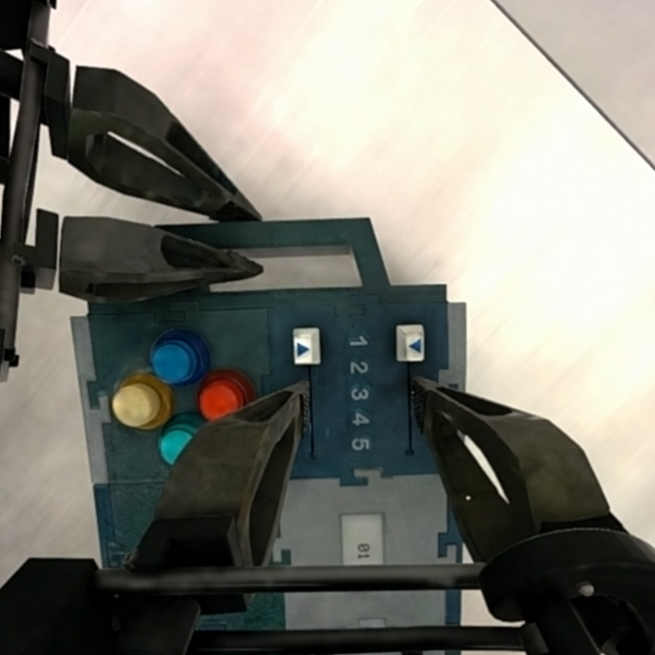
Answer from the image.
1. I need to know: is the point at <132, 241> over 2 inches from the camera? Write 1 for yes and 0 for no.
1
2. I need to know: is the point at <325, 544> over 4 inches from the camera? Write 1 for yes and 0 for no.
1
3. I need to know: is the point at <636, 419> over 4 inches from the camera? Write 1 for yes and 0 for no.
1
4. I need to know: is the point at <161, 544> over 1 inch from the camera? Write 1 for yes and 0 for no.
1
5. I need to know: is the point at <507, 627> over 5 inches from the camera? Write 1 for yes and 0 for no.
0
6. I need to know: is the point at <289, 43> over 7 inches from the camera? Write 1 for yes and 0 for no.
1
